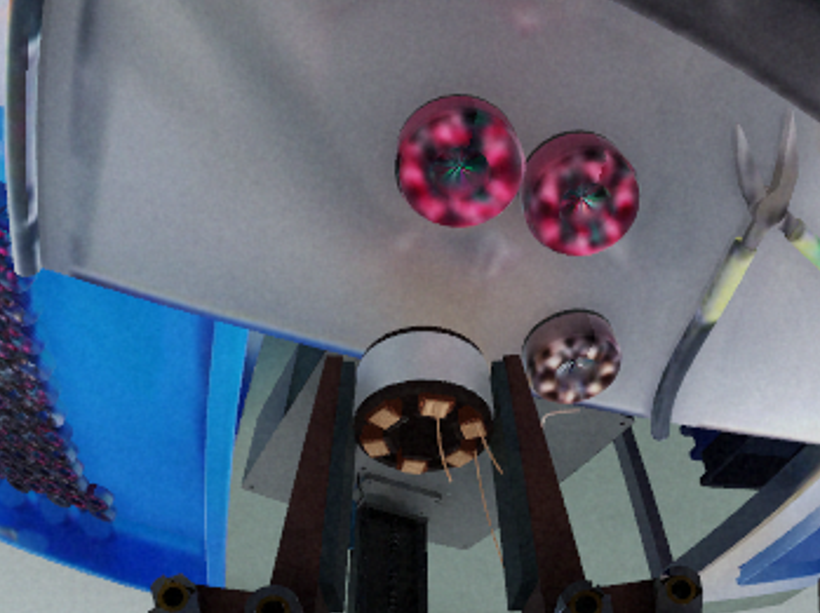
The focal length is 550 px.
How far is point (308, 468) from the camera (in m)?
0.108
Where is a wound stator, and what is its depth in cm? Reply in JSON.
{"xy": [398, 419], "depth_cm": 12.4}
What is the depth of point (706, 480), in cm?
88.6
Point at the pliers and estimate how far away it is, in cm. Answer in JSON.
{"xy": [767, 212], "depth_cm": 15.8}
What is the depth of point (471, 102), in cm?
14.0
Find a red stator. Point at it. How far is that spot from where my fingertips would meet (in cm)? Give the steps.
Where the fingertips would meet: at (422, 387), depth ≈ 14.1 cm
Red stator: at (600, 189), depth ≈ 15.1 cm
Forward = object depth − fingertip depth = 15.1 − 14.1 = 1.0 cm
Right of the fingertips ≈ 5.2 cm
Down from the fingertips ≈ -5.4 cm
Total distance = √(forward² + right² + down²) = √(1.0² + 5.2² + (-5.4)²) = 7.6 cm
